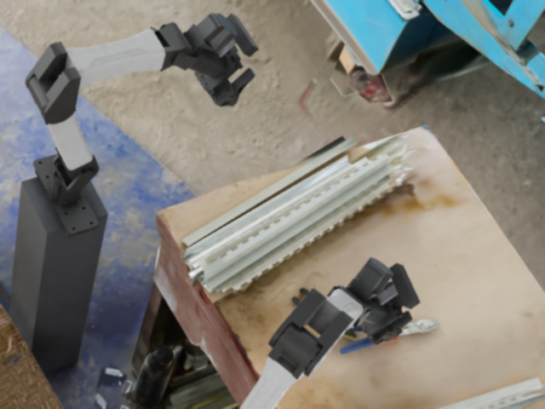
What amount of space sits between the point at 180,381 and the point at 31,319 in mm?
475

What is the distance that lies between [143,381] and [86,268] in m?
0.42

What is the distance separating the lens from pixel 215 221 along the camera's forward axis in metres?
2.50

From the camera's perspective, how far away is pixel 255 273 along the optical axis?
244.5 cm

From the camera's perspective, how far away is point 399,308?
7.619ft

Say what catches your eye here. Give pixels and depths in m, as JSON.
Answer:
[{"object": "dark water bottle", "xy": [146, 399], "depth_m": 2.976}, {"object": "long notched metal strip", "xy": [301, 221], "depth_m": 2.537}]

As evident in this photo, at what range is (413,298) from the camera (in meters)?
2.27

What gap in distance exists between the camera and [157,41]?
2171mm

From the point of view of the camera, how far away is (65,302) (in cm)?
272.5

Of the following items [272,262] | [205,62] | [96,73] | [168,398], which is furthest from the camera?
[168,398]

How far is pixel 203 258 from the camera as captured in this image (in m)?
2.45

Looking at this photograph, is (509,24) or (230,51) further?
(509,24)

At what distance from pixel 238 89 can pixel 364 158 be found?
45.8cm

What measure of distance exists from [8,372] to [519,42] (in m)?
1.62

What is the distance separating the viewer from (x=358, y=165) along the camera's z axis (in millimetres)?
2697

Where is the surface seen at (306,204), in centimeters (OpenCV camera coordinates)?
(7.6, -0.1, 254.3)

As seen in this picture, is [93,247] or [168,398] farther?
[168,398]

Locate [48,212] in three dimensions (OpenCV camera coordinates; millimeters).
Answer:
(-475, 17, 2444)
